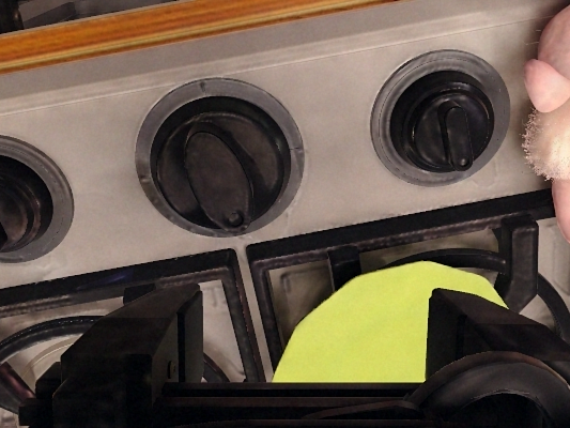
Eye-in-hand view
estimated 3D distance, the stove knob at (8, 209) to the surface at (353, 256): 0.118 metres
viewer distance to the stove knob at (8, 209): 0.203 metres
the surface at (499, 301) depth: 0.219 metres
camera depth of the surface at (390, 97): 0.207 metres
